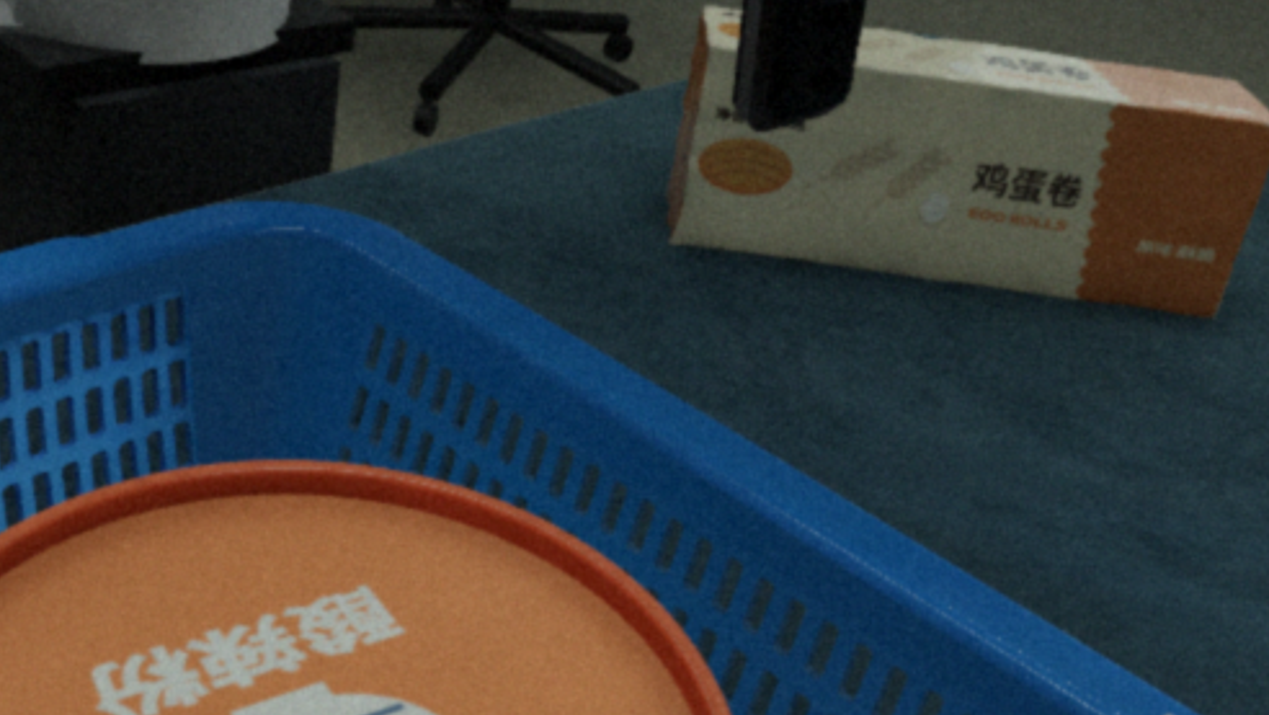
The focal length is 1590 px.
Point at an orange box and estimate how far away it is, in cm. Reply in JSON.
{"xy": [1118, 179], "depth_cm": 62.9}
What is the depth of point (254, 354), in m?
0.392
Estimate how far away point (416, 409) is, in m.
0.372
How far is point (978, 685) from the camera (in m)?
0.282
